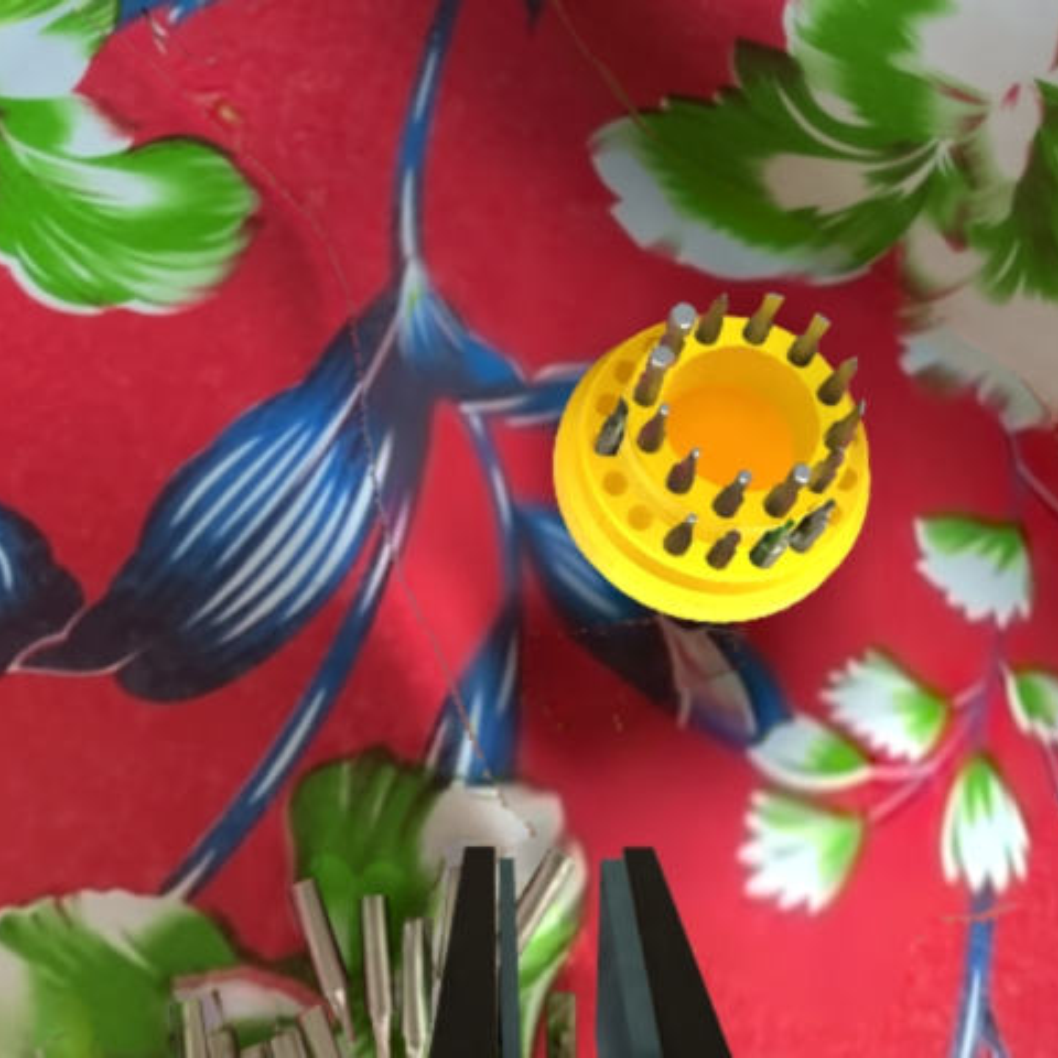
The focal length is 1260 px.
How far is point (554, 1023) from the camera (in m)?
0.190
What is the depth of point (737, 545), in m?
0.208
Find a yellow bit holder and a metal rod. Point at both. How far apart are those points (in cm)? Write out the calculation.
Yellow bit holder: at (686, 481), depth ≈ 19.7 cm
Metal rod: at (565, 1030), depth ≈ 19.0 cm
Difference in the image plane ≈ 8.5 cm
Depth difference = 19.7 - 19.0 = 0.7 cm
Distance = √(difference in the image plane² + depth difference²) = √(8.5² + 0.7²) = 8.5 cm
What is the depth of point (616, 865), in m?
0.164
